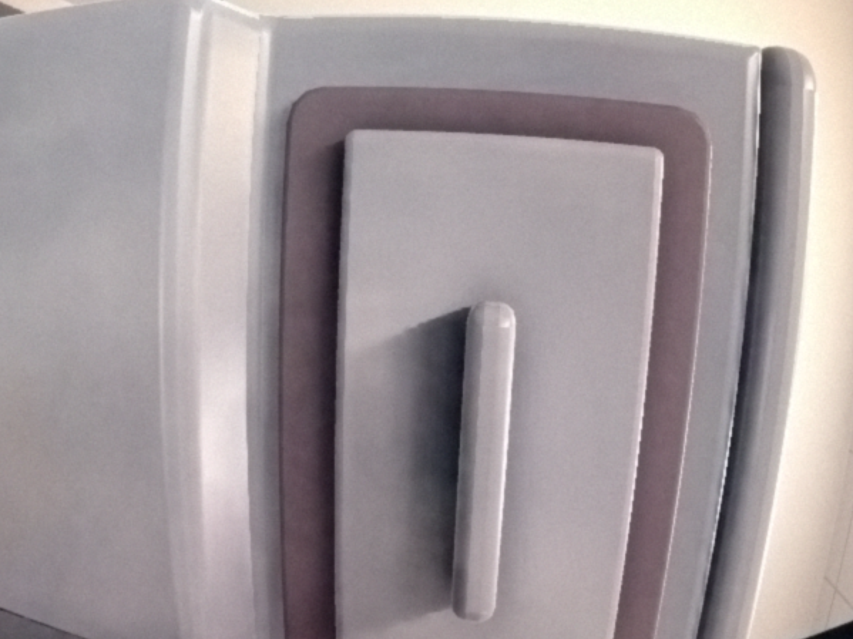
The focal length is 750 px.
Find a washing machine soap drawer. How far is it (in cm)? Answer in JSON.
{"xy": [493, 515], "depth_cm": 10.9}
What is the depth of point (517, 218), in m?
0.110
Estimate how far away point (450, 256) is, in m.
0.112
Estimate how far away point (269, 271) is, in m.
0.121
